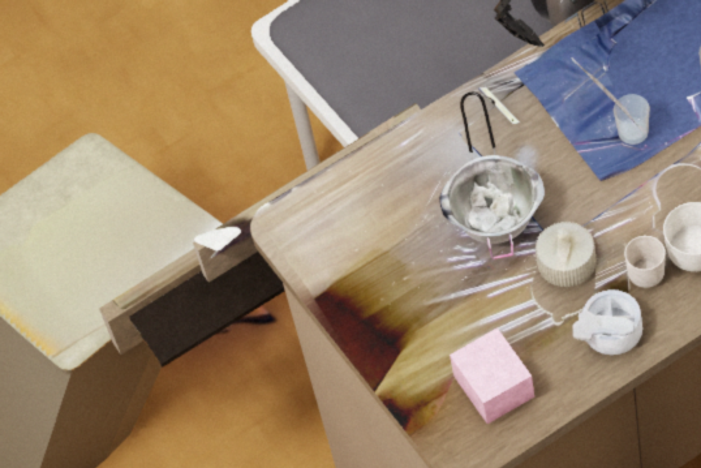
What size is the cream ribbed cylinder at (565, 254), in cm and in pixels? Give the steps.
Physical size: about 9.1 cm
Edges: (562, 221), (568, 286)
Size in pixels = sqrt((568 - 562)^2 + (286 - 221)^2) = 65 px
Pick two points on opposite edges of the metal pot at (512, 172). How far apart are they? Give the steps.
Physical size: about 12.6 cm
Edges: (441, 208), (511, 158)
Size in pixels = sqrt((511 - 441)^2 + (208 - 158)^2) = 86 px
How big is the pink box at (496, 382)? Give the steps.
Physical size: about 10.9 cm
Edges: (470, 343), (514, 408)
Size in pixels = sqrt((514 - 470)^2 + (408 - 343)^2) = 78 px
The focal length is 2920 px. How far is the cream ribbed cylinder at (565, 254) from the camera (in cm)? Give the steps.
Depth = focal length * physical size / size in pixels = 2920 * 9.1 / 65 = 408.8 cm
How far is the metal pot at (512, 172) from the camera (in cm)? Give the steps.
Depth = focal length * physical size / size in pixels = 2920 * 12.6 / 86 = 427.8 cm
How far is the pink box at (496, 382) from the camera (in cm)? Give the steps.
Depth = focal length * physical size / size in pixels = 2920 * 10.9 / 78 = 408.1 cm
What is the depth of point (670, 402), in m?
4.189
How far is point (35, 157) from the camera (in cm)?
519.7
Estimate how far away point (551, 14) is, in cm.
442.5
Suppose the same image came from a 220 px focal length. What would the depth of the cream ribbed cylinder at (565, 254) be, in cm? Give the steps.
Depth = focal length * physical size / size in pixels = 220 * 9.1 / 65 = 30.8 cm
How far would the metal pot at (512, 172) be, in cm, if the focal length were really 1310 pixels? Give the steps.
Depth = focal length * physical size / size in pixels = 1310 * 12.6 / 86 = 191.9 cm
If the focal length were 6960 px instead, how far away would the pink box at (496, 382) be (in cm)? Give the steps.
Depth = focal length * physical size / size in pixels = 6960 * 10.9 / 78 = 972.6 cm
